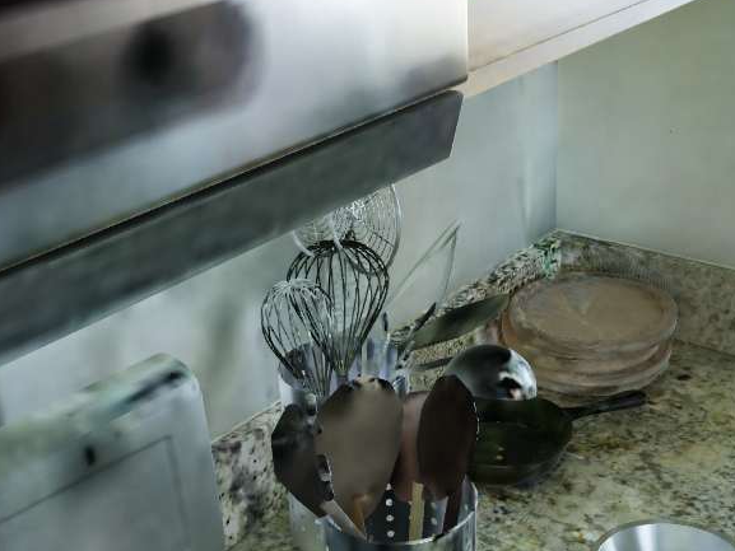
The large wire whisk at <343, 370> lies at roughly 122 centimeters from the camera.
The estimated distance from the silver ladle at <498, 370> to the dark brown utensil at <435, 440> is 11 centimeters.
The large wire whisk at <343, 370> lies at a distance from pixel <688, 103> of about 57 centimeters.
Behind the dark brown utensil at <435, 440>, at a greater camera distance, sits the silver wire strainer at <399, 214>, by 23 centimeters.
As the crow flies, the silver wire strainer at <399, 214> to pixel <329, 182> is 56 centimeters.
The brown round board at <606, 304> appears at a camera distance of 155 centimeters.
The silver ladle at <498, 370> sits 108 centimeters from the camera.
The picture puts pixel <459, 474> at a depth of 96 centimeters.
